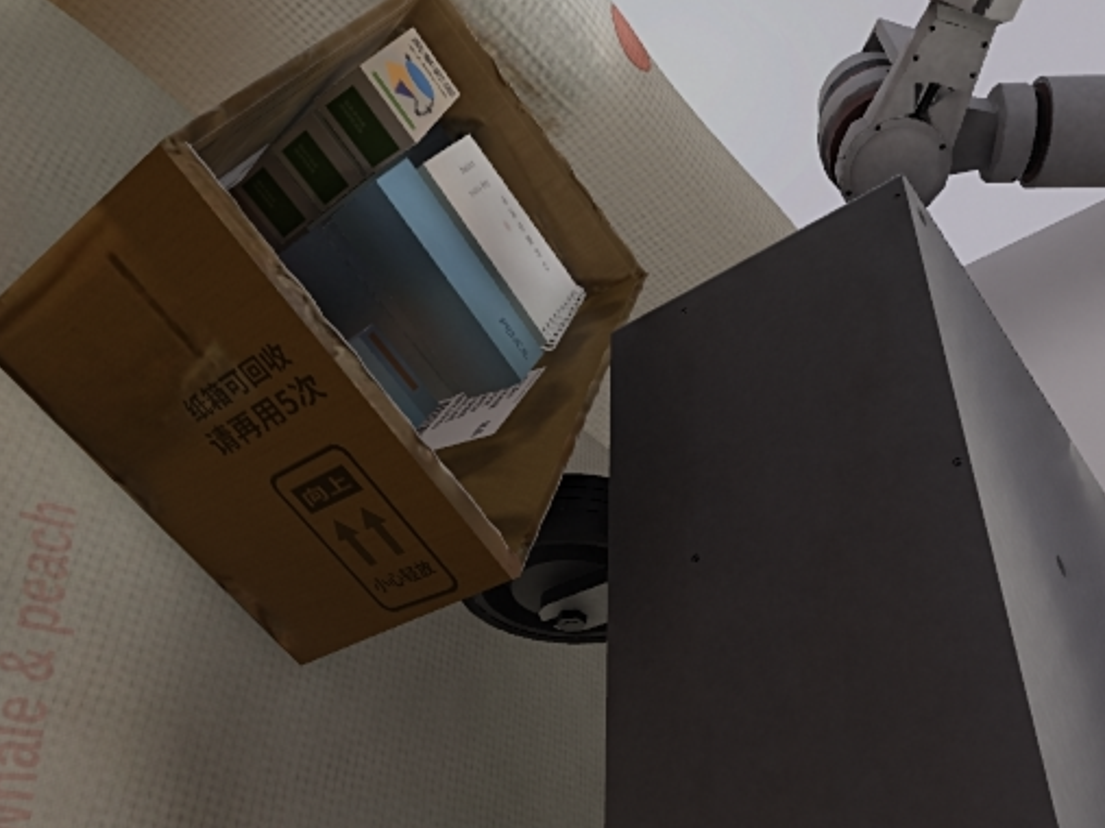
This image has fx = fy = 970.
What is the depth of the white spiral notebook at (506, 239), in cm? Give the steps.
Physical span ≈ 13.8 cm
Opposite edges: (444, 150), (567, 326)
Span in the image = √((567 - 444)² + (326 - 150)²) = 215 px
Depth = focal length · physical span / span in the image = 970 · 13.8 / 215 = 62.3 cm
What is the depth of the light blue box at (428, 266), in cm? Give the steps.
Physical span ≈ 14.7 cm
Opposite edges: (368, 187), (516, 384)
Span in the image = √((516 - 368)² + (384 - 187)²) = 246 px
Depth = focal length · physical span / span in the image = 970 · 14.7 / 246 = 58.0 cm
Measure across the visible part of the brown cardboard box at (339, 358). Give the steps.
Physical span ≈ 36.1 cm
Opposite edges: (162, 529), (557, 150)
Span in the image = √((557 - 162)² + (529 - 150)²) = 547 px
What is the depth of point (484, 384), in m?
0.63
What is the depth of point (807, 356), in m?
0.49
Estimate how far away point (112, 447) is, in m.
0.52
